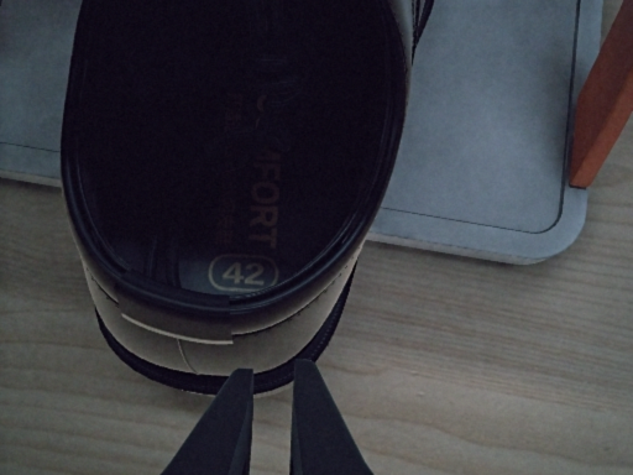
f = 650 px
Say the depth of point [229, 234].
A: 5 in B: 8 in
B
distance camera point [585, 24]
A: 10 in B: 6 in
A
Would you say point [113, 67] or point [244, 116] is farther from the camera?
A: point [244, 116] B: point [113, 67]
A
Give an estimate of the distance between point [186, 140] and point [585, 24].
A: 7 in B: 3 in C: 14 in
A
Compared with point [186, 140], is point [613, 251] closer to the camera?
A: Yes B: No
B
